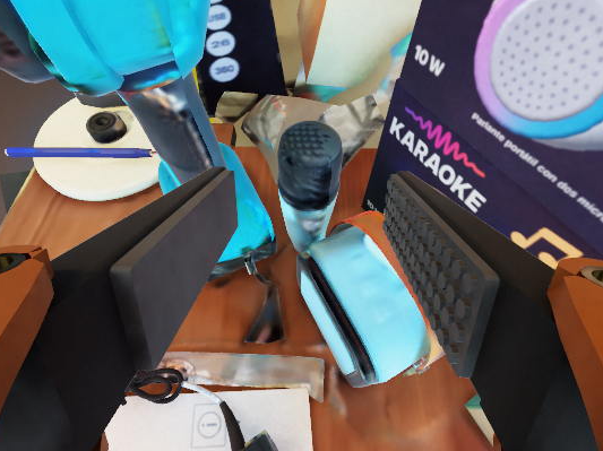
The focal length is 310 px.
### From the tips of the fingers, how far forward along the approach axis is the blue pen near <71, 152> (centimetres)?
18.7

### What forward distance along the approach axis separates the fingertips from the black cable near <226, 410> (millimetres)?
31

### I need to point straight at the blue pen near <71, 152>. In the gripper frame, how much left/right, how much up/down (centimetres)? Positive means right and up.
(-22.3, -1.7)

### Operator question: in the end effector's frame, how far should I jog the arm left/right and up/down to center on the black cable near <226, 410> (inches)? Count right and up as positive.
(-2.1, -5.9)

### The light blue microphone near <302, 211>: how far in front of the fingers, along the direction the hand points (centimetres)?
7.7

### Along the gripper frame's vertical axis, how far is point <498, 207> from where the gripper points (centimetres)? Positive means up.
-2.0

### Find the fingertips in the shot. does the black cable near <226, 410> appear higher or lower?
lower

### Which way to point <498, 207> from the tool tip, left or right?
right

